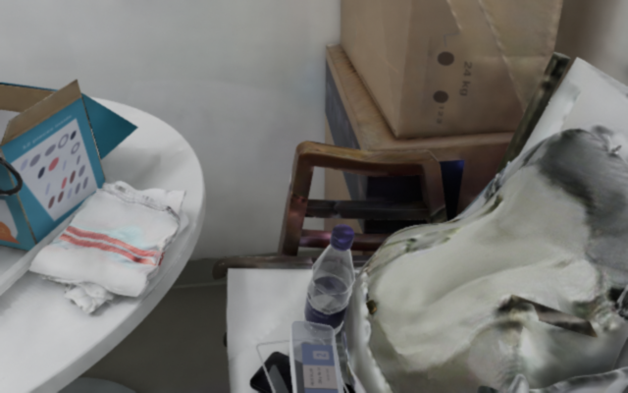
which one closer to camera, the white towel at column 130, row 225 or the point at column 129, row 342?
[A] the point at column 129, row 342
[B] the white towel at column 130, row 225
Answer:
B
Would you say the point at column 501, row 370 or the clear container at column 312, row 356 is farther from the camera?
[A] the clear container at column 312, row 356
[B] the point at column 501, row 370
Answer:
A
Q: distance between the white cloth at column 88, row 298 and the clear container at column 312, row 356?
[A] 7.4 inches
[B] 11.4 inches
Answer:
B
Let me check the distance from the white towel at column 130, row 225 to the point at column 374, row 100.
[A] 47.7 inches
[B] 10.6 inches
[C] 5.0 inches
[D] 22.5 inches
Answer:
D
